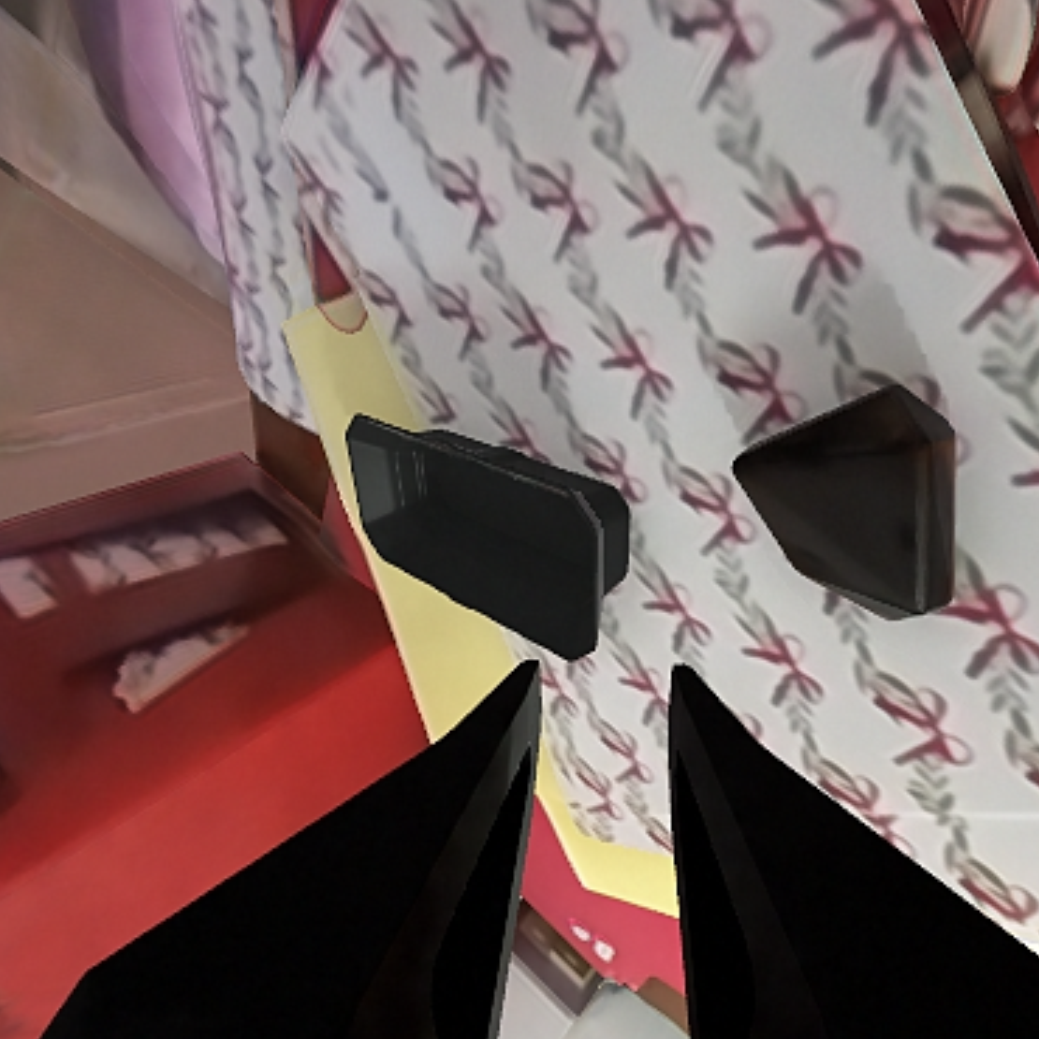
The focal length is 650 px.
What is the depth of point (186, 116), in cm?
69.8
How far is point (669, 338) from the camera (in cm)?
15.9
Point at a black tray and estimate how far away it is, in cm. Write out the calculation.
Pixel: (422, 492)
Edges: (447, 597), (508, 449)
Apparent size = √((508 − 447)² + (597 − 449)²) = 160 px
Real size ≈ 5.3 cm
Depth = focal length × real size ÷ apparent size = 650 × 5.3 ÷ 160 = 21.5 cm
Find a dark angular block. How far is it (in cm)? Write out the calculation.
Pixel: (863, 459)
Edges: (826, 413), (915, 617)
Apparent size = √((915 − 826)² + (617 − 413)²) = 223 px
Real size ≈ 4.4 cm
Depth = focal length × real size ÷ apparent size = 650 × 4.4 ÷ 223 = 12.8 cm
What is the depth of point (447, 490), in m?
0.236
